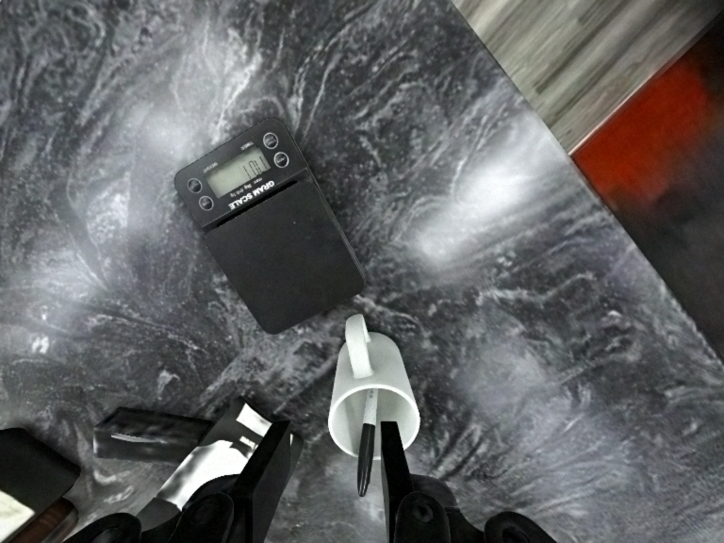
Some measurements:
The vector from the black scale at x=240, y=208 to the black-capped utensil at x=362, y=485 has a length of 275 mm.
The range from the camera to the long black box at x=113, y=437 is 286 mm.
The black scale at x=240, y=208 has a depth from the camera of 240 mm.
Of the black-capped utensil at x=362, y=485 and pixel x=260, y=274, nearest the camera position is the black-capped utensil at x=362, y=485.
